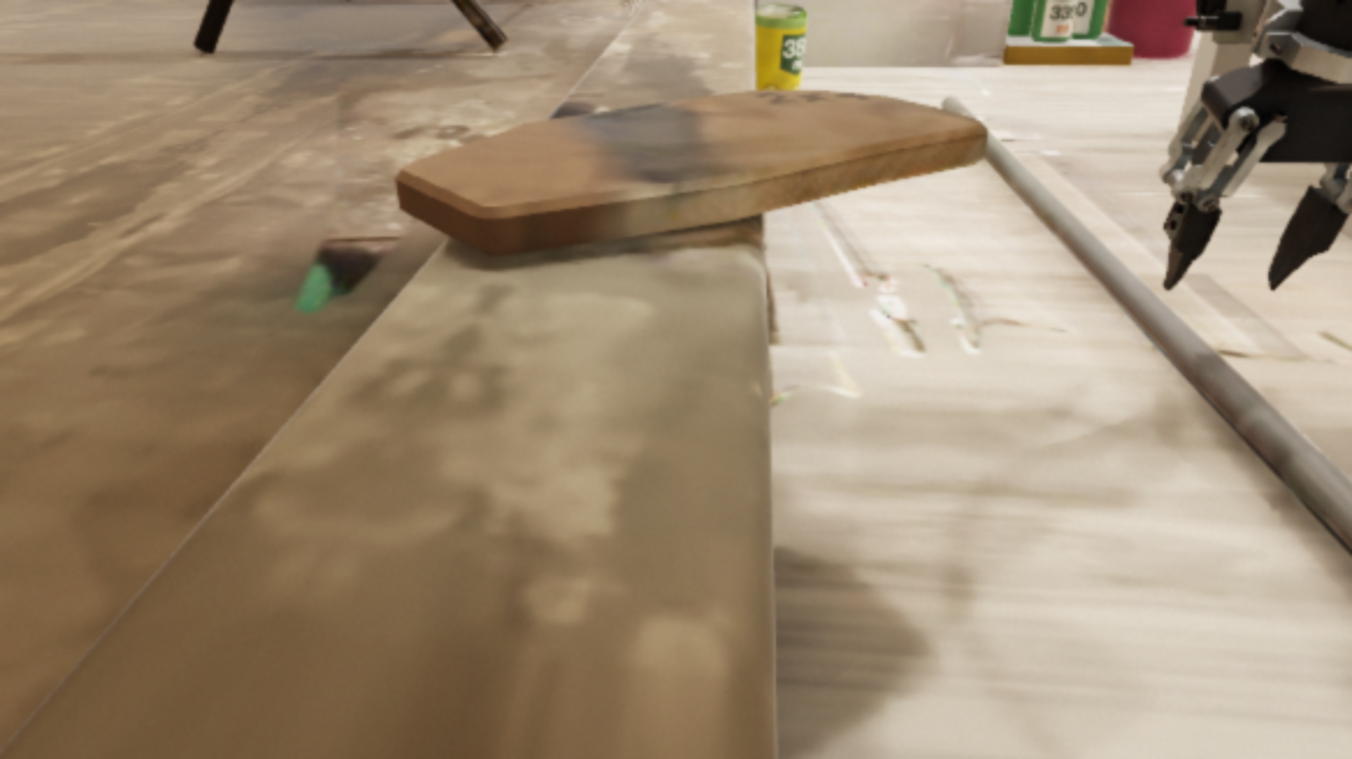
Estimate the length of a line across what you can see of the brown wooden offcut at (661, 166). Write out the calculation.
Actual span ≈ 19.6 cm
Endpoints: (399, 207), (975, 118)
Apparent span = √((975 − 399)² + (207 − 118)²) = 583 px
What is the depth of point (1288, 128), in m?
0.386
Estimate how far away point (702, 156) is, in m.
0.260
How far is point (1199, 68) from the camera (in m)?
0.884
